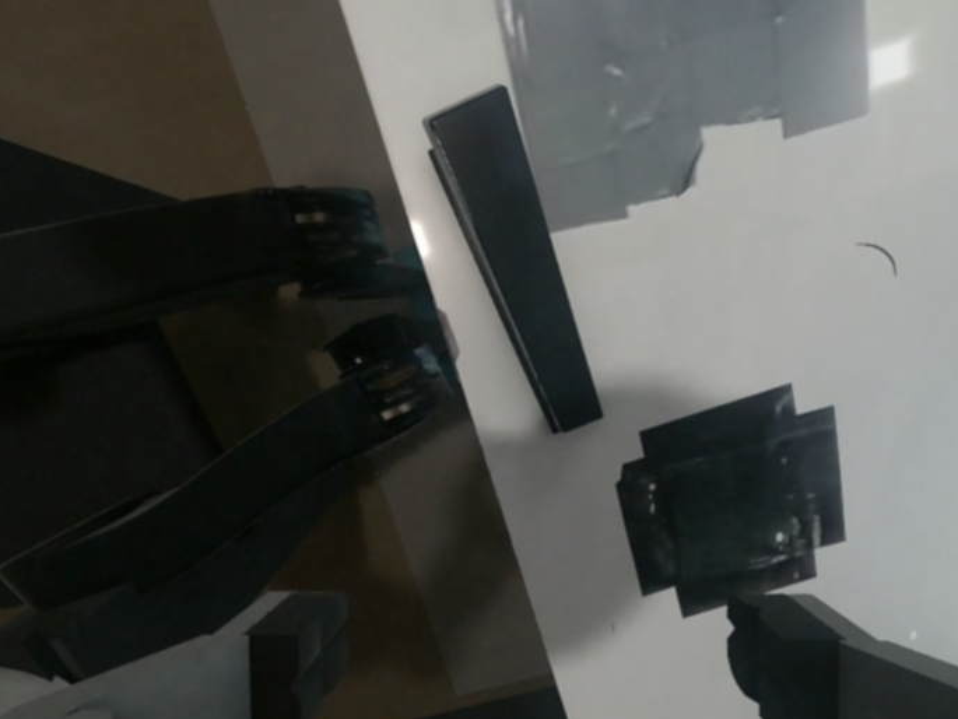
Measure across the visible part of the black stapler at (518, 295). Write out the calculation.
Real size ≈ 14.9 cm
Endpoints: (461, 99), (559, 432)
Apparent size = √((559 − 461)² + (432 − 99)²) = 347 px
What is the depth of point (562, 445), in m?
0.249
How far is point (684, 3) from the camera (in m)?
0.196
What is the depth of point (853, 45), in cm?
20.4
